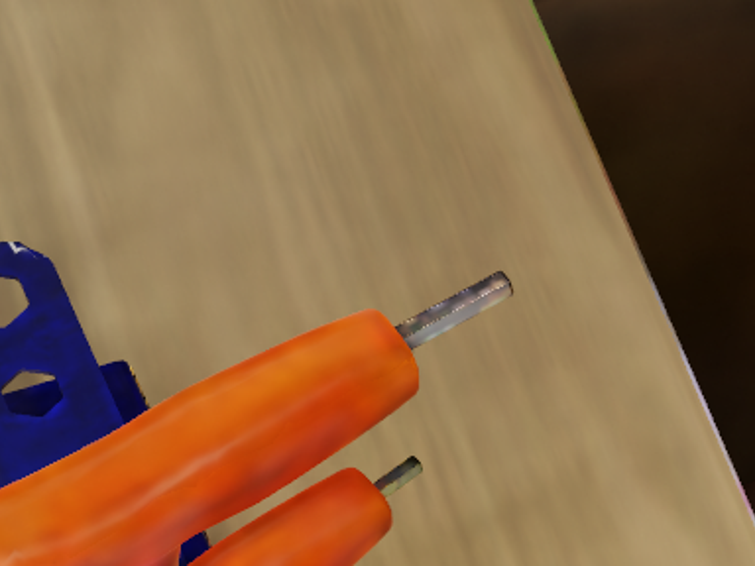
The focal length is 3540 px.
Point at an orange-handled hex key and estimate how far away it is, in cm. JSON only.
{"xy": [87, 515], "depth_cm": 50.9}
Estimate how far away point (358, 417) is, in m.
0.525
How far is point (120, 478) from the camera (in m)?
0.512
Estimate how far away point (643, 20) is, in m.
1.212
